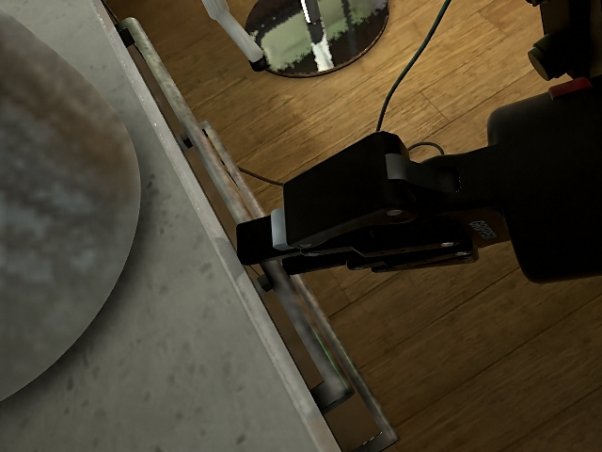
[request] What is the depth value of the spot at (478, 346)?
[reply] About 993 mm
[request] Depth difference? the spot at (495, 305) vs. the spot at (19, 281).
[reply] About 885 mm
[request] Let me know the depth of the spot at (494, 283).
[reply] About 1040 mm
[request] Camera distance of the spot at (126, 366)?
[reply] About 166 mm
